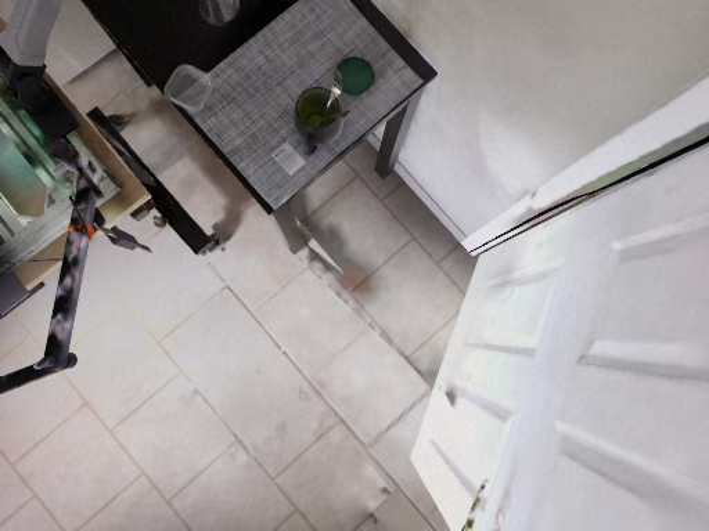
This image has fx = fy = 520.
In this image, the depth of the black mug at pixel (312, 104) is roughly 112.0 cm.
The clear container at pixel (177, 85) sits 113.9 cm from the camera.
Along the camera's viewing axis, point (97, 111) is 177.0 cm out.
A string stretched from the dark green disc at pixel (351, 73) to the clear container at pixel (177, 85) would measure 38.1 cm.
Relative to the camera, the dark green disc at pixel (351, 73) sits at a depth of 116.1 cm.
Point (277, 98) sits 115.0 cm from the camera.
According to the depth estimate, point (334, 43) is 117.1 cm from the camera.
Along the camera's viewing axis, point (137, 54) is 115.1 cm out.
